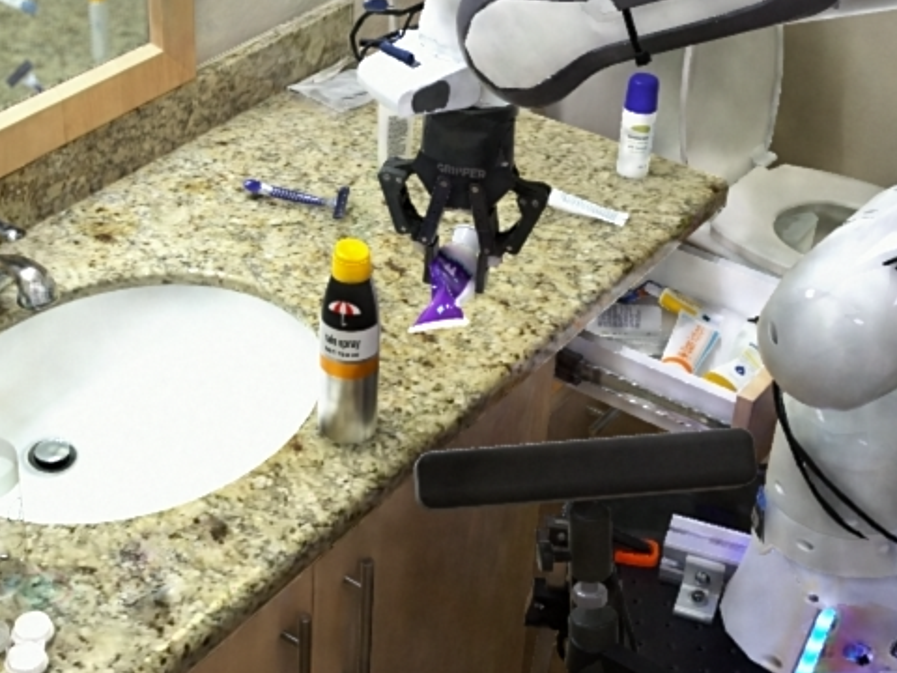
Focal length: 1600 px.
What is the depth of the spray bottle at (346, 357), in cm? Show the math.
True size ~ 5.2 cm
Opposite edges: (319, 357), (378, 358)
Apparent size = sqrt((378 - 319)**2 + (358 - 357)**2) = 59 px
Depth = focal length * true size / apparent size = 1600 * 5.2 / 59 = 141.0 cm
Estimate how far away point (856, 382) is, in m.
1.063
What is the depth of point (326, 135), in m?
1.954
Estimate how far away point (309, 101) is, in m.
2.032
